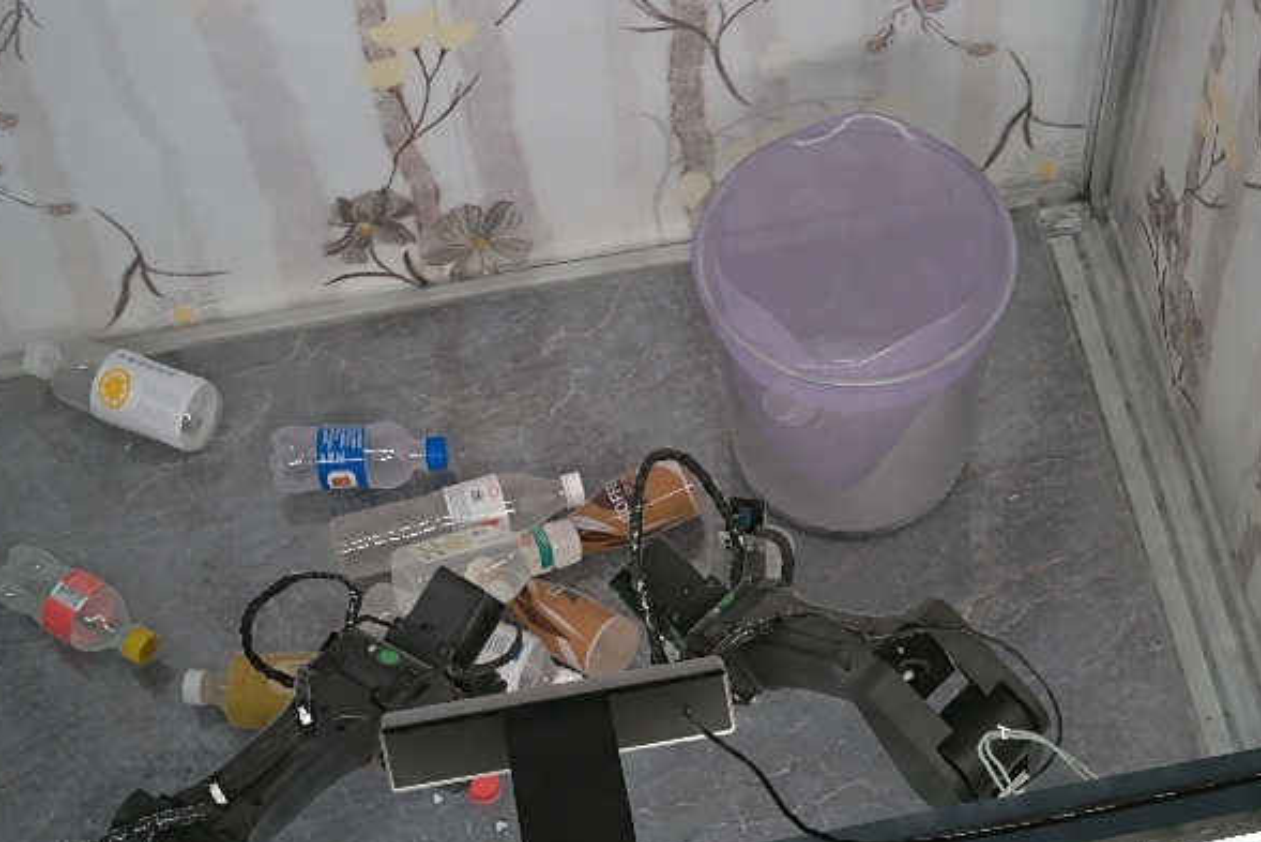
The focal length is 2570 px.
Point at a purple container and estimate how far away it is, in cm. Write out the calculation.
Position in the image: (921, 271)
Edges: (719, 334), (999, 194)
Apparent span = √((999 − 719)² + (334 − 194)²) = 313 px
Physical span ≈ 26.2 cm
Distance from the camera = focal length × physical span / apparent span = 2570 × 26.2 / 313 = 215.1 cm
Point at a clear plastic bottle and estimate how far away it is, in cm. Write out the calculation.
Position in the image: (174, 412)
Edges: (42, 357), (218, 424)
Apparent span = √((218 − 42)² + (424 − 357)²) = 188 px
Physical span ≈ 17.1 cm
Distance from the camera = focal length × physical span / apparent span = 2570 × 17.1 / 188 = 233.8 cm
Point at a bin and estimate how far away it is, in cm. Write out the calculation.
Position in the image: (816, 468)
Edges: (732, 429), (969, 435)
Apparent span = √((969 − 732)² + (435 − 429)²) = 237 px
Physical span ≈ 20.5 cm
Distance from the camera = focal length × physical span / apparent span = 2570 × 20.5 / 237 = 222.3 cm
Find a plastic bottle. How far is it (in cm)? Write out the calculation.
Position in the image: (292, 470)
Edges: (270, 459), (425, 455)
Apparent span = √((425 − 270)² + (459 − 455)²) = 155 px
Physical span ≈ 13.8 cm
Distance from the camera = focal length × physical span / apparent span = 2570 × 13.8 / 155 = 228.8 cm
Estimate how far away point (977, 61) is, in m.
2.340
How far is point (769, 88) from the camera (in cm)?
231.9
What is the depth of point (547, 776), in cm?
115.8
